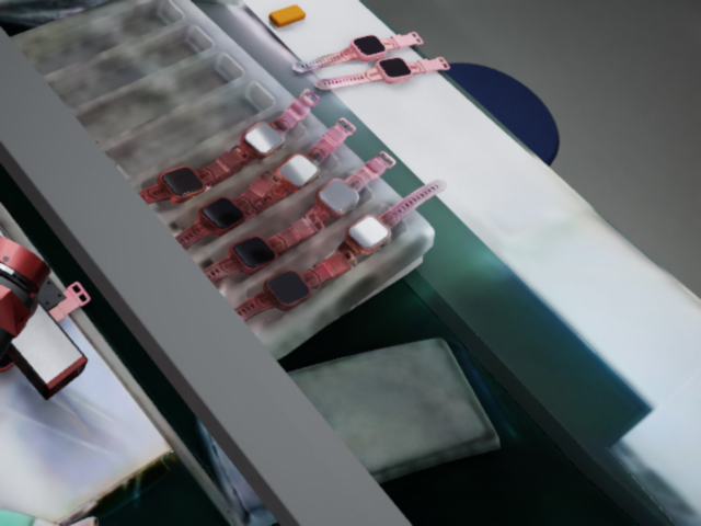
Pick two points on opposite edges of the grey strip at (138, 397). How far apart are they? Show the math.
Real size ~ 28.7 cm
Opposite edges: (72, 310), (231, 519)
Size in the image = sqrt((231 - 72)**2 + (519 - 310)**2) = 263 px
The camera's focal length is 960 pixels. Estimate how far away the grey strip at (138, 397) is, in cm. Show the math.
Distance = focal length * real size / size in the image = 960 * 28.7 / 263 = 104.8 cm
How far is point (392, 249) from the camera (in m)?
1.161
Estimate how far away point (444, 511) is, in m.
1.034
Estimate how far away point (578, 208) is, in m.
1.387
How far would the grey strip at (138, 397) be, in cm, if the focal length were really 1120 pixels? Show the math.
Distance = focal length * real size / size in the image = 1120 * 28.7 / 263 = 122.2 cm
